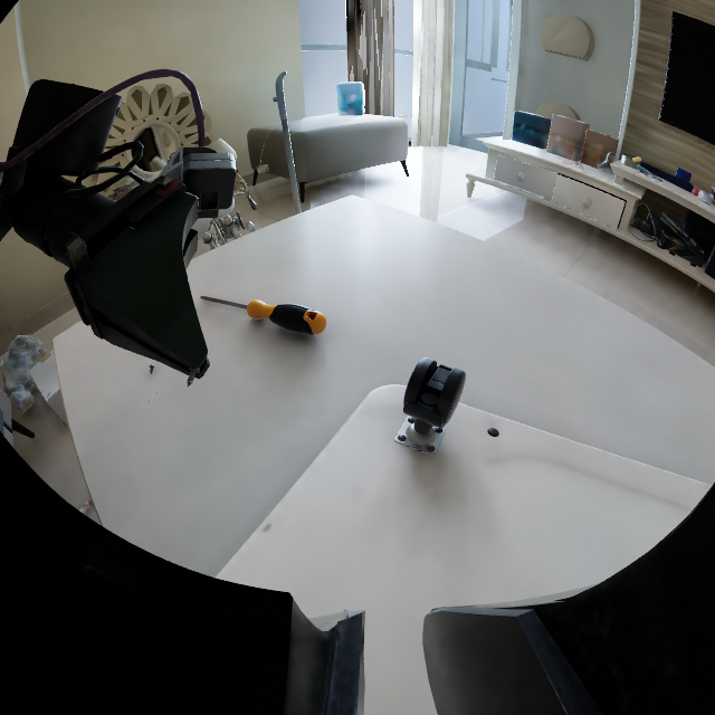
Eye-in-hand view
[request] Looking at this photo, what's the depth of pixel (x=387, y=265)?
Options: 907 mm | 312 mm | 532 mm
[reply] 532 mm
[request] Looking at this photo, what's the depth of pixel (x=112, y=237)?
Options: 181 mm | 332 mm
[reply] 181 mm
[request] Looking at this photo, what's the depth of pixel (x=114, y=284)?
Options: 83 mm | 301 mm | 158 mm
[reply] 158 mm
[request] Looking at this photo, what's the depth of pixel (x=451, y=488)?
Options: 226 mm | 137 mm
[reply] 226 mm
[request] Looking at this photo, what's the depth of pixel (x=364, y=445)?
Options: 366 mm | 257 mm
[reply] 257 mm
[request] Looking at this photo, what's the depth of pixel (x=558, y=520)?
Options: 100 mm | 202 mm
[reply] 202 mm
